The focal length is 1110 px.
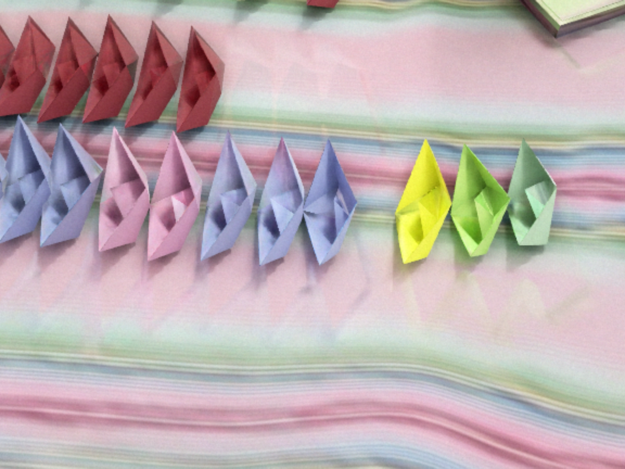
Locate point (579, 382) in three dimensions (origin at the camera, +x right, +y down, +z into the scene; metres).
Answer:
(0.149, 0.083, 0.616)

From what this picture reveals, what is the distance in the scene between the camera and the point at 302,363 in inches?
24.31

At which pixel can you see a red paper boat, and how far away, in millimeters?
(33, 40), 725 millimeters

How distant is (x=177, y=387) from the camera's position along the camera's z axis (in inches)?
24.05

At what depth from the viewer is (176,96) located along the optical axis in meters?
0.707

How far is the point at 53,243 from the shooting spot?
0.653 meters

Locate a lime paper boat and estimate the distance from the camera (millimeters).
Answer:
(470, 201), 676 millimeters

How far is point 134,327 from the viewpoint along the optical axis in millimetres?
627

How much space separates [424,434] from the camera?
1.966 feet

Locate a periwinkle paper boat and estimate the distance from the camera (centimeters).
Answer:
(66, 224), 63.8 centimeters

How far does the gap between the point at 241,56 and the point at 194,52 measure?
0.031 m

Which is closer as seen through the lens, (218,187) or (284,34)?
(218,187)

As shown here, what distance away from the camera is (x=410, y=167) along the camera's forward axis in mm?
691

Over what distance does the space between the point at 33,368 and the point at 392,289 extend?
8.17 inches

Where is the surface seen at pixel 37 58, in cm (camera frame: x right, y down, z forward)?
(-17.4, -11.1, 70.2)

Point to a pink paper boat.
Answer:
(178, 213)

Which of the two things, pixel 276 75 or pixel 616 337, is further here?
pixel 276 75

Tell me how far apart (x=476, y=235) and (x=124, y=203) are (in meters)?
0.210

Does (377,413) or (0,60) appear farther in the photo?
(0,60)

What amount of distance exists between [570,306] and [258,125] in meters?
0.221

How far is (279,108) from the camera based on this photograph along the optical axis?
704 millimetres
